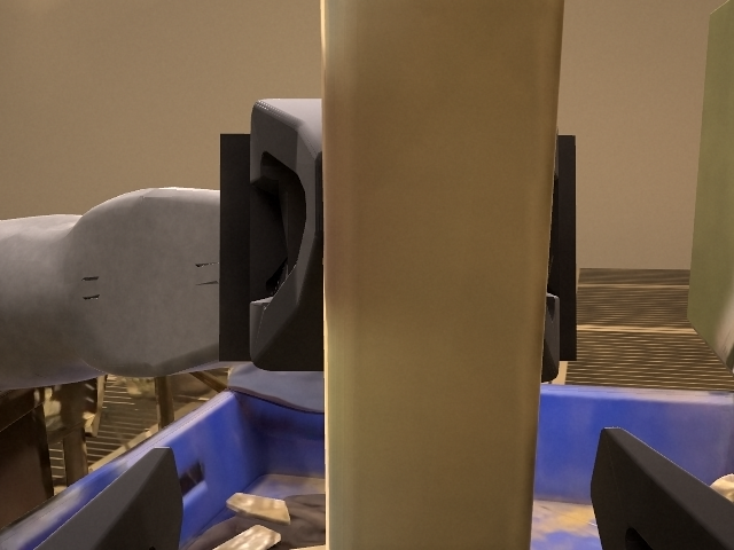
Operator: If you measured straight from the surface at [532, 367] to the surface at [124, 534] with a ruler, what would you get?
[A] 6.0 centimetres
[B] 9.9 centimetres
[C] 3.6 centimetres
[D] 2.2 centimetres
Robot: [A]
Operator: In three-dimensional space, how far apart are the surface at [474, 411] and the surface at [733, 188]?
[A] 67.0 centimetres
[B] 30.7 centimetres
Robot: [A]
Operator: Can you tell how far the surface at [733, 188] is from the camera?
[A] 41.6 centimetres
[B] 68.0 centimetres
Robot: [B]
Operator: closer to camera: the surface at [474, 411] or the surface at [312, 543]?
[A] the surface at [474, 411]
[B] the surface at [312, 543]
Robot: [A]
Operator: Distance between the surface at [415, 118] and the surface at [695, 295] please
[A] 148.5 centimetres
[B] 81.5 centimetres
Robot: [B]
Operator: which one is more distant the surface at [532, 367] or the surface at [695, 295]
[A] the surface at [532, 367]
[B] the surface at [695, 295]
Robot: [B]
